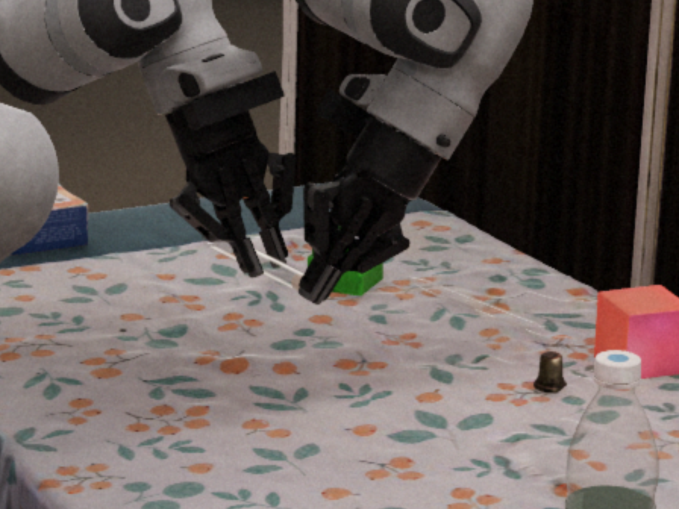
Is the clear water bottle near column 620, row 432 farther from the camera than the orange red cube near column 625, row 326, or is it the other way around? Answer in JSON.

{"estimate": "orange red cube"}

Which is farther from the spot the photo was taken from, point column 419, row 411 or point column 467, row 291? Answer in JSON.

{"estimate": "point column 467, row 291"}

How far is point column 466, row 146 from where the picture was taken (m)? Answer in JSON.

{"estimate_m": 2.72}

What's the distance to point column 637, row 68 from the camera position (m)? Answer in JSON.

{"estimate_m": 2.71}

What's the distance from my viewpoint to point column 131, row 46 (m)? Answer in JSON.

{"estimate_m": 1.90}

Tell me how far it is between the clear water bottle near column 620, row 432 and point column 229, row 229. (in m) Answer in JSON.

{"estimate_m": 0.65}

